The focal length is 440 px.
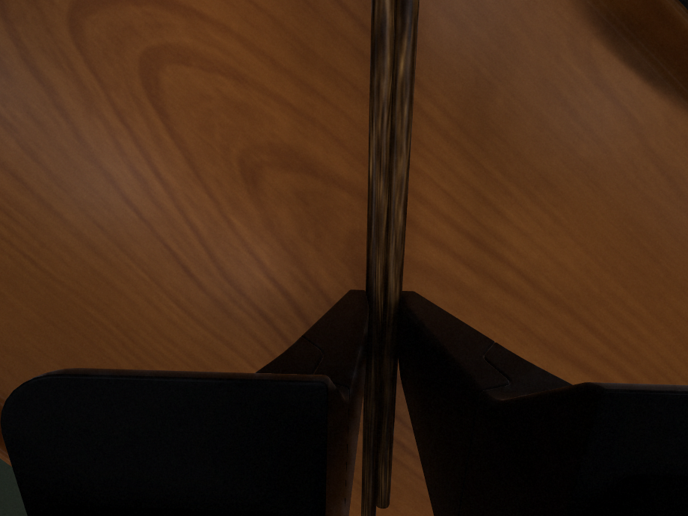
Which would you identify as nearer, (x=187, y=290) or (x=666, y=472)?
(x=666, y=472)

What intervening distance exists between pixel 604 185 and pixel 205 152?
5.44 inches

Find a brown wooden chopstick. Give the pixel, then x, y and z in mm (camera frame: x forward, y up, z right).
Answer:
(374, 254), at (102, 1, 7)

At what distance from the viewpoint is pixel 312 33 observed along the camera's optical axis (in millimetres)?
144

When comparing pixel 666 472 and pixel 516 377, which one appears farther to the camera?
pixel 516 377

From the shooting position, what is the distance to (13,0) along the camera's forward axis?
14.1 centimetres

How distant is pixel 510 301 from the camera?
161 mm

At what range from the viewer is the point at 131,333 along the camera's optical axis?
162 mm

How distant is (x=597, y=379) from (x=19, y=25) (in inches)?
9.30

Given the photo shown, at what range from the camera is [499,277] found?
160 millimetres

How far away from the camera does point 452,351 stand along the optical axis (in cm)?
7.3

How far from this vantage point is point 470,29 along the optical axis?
0.473 ft

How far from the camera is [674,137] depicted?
5.96 inches

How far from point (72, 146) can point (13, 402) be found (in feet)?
0.456

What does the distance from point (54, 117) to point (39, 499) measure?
0.145 metres

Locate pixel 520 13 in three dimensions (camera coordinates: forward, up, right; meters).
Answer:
(0.144, 0.080, 0.058)

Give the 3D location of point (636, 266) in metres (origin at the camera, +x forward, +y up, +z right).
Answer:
(0.159, -0.003, 0.104)

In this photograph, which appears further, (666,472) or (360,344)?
(360,344)
